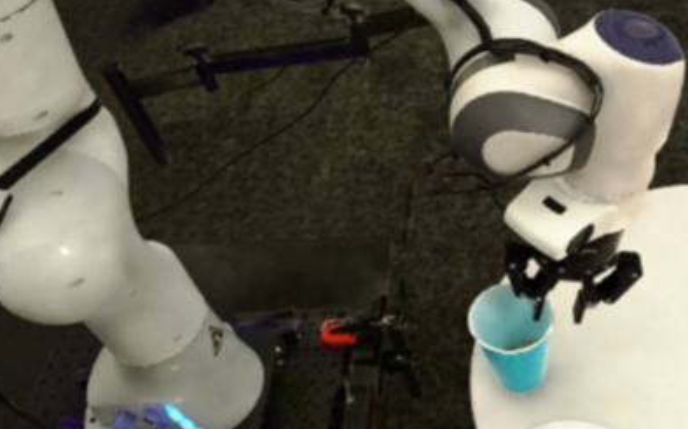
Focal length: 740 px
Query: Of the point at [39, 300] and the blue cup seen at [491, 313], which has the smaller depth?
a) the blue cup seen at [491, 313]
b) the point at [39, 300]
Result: b)
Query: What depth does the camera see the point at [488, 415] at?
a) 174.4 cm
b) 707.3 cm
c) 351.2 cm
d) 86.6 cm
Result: d)
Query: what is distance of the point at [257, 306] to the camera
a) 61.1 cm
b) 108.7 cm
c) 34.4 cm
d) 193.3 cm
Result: b)
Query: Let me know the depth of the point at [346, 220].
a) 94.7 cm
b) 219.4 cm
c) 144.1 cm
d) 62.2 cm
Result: b)
